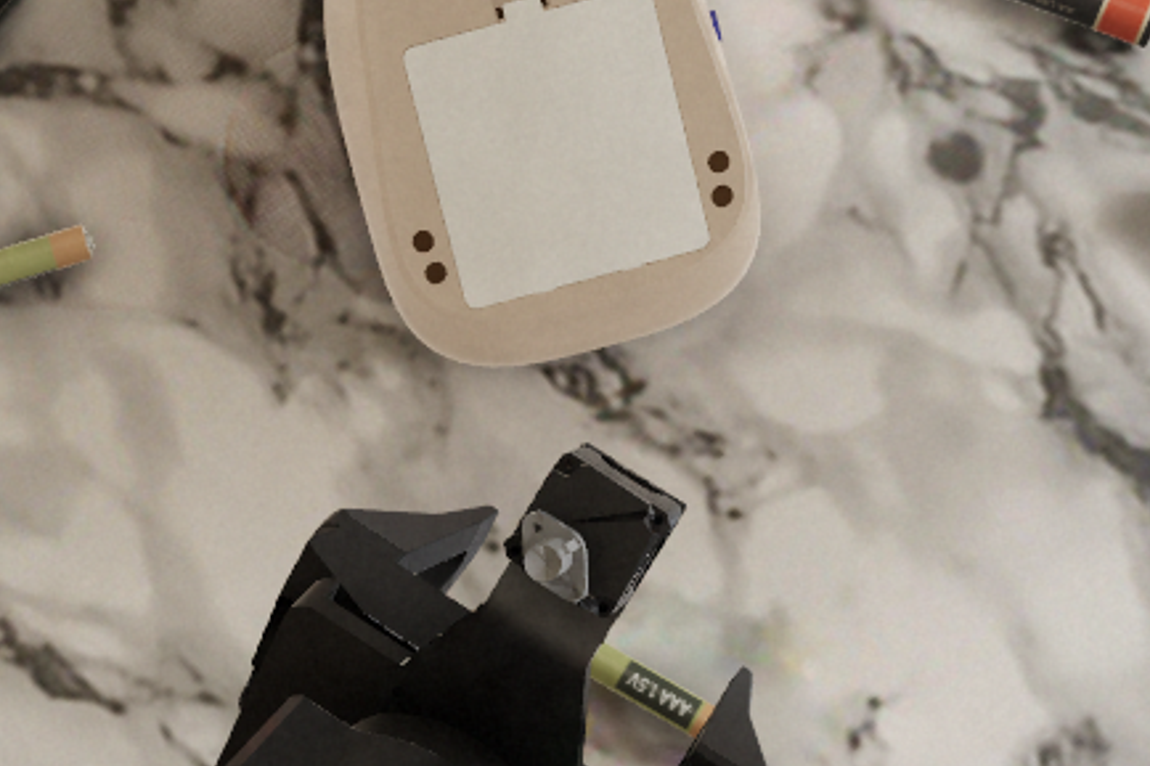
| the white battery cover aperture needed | 7 cm |
